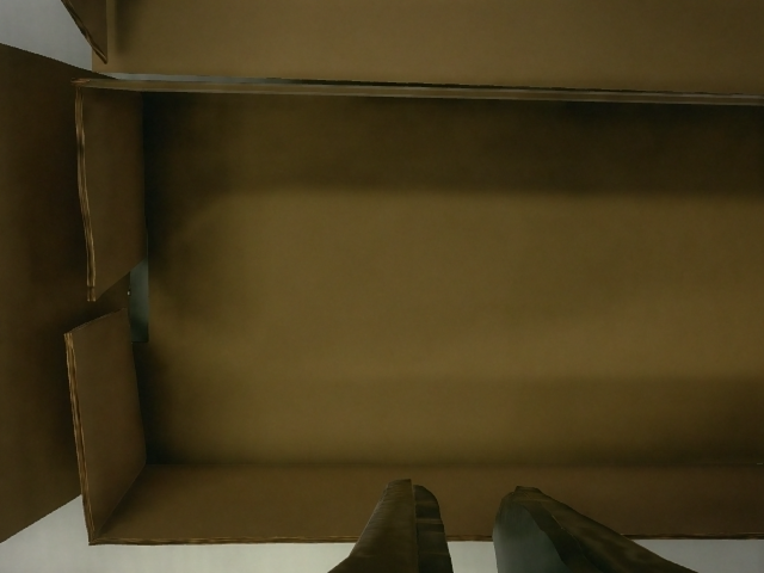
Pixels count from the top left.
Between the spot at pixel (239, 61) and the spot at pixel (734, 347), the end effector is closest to the spot at pixel (239, 61).
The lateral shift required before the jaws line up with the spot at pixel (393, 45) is 0.9cm left.
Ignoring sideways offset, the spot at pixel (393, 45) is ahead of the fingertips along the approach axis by 6.9cm.
